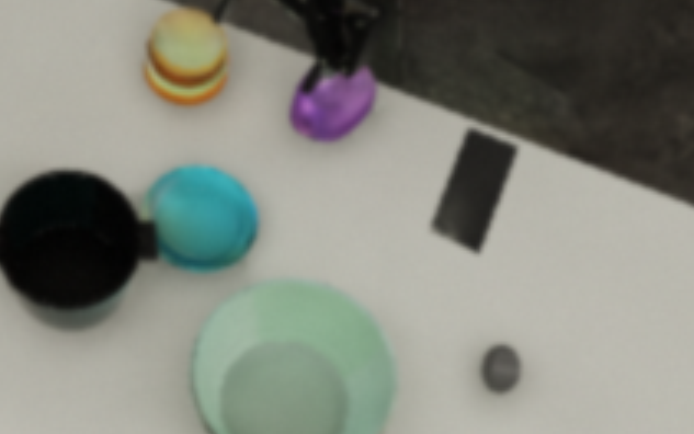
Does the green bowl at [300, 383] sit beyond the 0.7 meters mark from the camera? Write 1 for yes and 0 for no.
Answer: 1
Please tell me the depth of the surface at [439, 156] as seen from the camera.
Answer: 1.4 meters
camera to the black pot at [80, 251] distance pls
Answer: 1.3 meters
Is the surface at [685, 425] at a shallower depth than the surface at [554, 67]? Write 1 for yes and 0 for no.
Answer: 1
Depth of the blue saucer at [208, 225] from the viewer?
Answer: 1.3 meters
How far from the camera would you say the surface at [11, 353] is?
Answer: 1.3 meters
